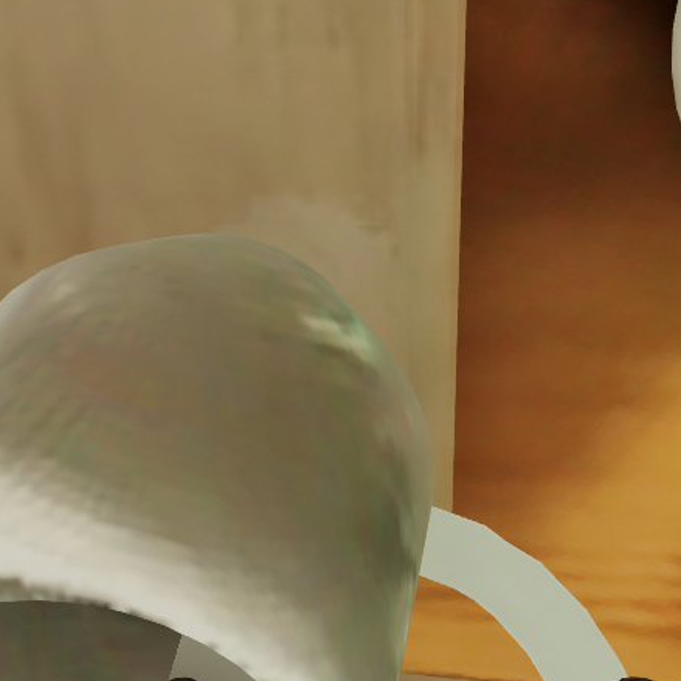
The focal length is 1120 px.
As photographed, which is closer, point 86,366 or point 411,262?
point 86,366

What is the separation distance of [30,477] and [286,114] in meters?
0.109

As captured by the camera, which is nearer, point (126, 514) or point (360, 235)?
point (126, 514)

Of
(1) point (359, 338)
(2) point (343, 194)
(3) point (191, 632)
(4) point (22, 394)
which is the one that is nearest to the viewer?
(3) point (191, 632)

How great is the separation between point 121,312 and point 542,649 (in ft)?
0.317

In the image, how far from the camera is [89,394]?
16.0 cm

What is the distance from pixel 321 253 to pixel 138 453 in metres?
0.101

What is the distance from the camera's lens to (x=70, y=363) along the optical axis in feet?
0.550

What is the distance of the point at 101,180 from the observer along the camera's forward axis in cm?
23.8

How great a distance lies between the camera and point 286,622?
13.8cm

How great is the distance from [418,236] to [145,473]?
103 mm

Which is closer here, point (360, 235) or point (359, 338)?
point (359, 338)

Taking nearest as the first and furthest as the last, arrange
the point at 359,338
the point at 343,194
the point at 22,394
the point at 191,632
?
the point at 191,632
the point at 22,394
the point at 359,338
the point at 343,194

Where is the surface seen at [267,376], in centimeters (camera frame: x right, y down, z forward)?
(-1.1, 0.6, 17.3)

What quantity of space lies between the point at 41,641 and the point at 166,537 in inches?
3.63

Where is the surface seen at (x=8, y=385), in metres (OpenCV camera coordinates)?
(-0.049, 0.007, 0.168)

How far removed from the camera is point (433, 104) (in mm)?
220

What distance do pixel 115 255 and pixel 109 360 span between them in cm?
3.5

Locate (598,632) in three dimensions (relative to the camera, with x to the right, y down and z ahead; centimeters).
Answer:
(4.7, 5.4, 20.2)

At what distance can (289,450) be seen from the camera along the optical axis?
16.2cm

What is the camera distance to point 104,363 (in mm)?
166

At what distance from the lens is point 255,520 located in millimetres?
147

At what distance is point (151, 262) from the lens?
7.59 inches
